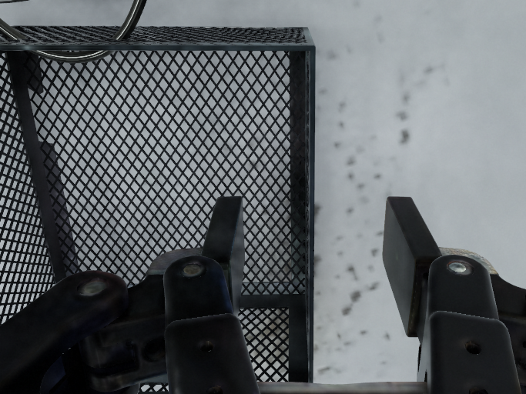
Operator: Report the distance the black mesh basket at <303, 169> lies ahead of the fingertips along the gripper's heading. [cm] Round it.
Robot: 4 centimetres
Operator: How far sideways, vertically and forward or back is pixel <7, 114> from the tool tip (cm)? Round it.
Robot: Left by 10 centimetres / up by 3 centimetres / forward by 3 centimetres
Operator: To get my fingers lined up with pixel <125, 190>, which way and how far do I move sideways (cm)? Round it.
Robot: Left by 7 centimetres
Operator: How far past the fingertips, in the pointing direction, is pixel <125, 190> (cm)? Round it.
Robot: 4 centimetres
